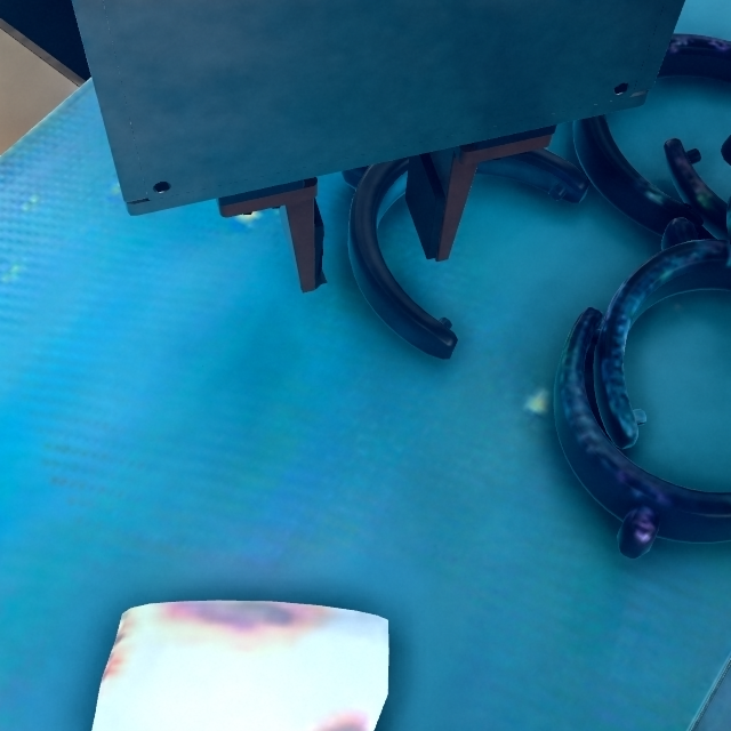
How far is the dark curved hook at x=708, y=259 from me, looking through this camera?
Answer: 399 millimeters.
Compute the depth of the spot at pixel x=546, y=103 in camera coordinates.
Answer: 321 millimeters.
Give me the depth of the spot at pixel x=617, y=199.
Answer: 429 millimeters.
Does the spot at pixel x=399, y=131 fall at a range of less than 200 millimeters from the camera?
Answer: No.
